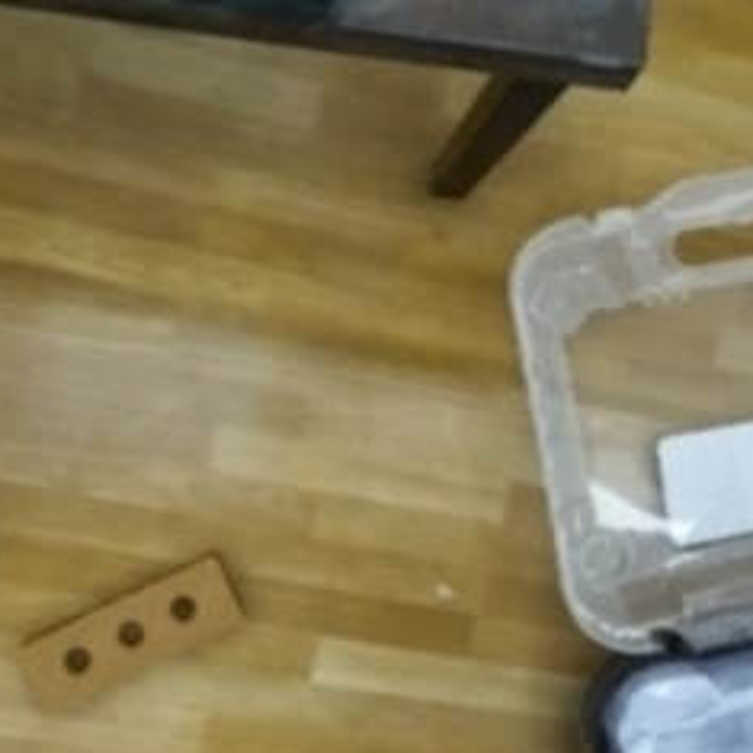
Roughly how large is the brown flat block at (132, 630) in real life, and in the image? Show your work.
Real span ~ 11.7 cm
Edges: (29, 683), (233, 580)
Span in pixels = sqrt((233 - 29)**2 + (683 - 580)**2) = 229 px
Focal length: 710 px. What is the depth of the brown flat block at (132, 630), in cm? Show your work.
Distance = focal length * real span / span in pixels = 710 * 11.7 / 229 = 36.3 cm
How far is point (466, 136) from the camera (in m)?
0.33
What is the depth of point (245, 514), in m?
0.40
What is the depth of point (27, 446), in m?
0.39
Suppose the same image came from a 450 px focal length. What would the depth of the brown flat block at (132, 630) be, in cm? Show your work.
Distance = focal length * real span / span in pixels = 450 * 11.7 / 229 = 23.0 cm
